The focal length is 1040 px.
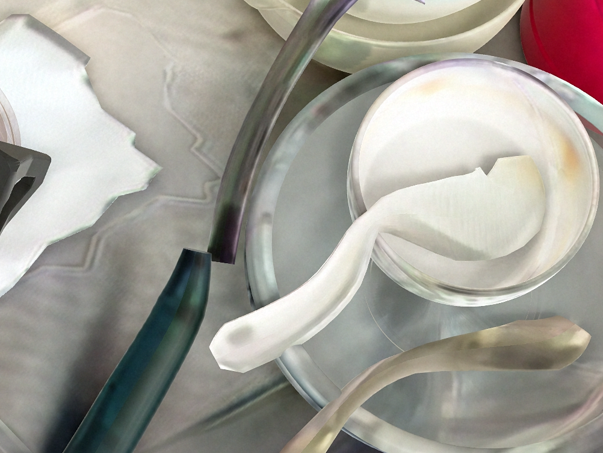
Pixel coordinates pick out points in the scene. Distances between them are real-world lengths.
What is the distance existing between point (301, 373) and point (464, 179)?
114 millimetres

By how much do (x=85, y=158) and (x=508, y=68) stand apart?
0.667 feet

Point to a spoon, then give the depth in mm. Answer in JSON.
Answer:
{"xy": [538, 335], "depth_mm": 457}

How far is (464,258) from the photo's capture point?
453 mm

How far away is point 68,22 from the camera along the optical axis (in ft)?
1.76

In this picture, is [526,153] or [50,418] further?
[526,153]

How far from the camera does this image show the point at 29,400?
45.8cm

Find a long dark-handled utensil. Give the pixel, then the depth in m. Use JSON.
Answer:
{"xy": [175, 316], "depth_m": 0.430}

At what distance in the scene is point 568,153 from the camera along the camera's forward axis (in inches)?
18.22

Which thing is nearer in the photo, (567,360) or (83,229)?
(567,360)

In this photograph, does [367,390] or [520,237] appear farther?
[520,237]

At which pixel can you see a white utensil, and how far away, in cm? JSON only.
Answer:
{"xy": [455, 215], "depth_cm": 45.1}

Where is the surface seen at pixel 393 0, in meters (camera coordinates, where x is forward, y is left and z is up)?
(0.459, -0.040, 0.099)

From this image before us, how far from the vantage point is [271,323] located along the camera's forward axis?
41.5 centimetres

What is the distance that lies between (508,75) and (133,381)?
0.21 m

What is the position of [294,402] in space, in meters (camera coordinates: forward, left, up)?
(0.468, 0.003, -0.079)

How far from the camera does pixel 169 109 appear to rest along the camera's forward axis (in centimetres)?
52.1

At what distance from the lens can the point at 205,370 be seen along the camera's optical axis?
1.543 ft

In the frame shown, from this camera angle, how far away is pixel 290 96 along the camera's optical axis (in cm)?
53.0

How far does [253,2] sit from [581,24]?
0.15m
